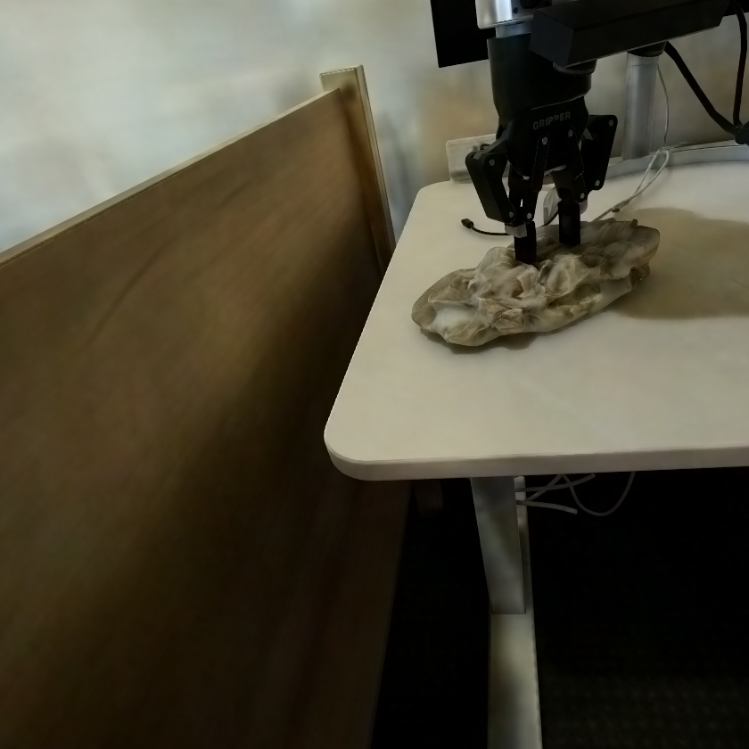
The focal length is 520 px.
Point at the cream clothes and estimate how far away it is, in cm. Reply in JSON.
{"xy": [553, 297], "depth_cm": 44.5}
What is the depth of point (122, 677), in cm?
29.2
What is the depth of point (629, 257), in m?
0.47
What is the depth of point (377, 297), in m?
0.59
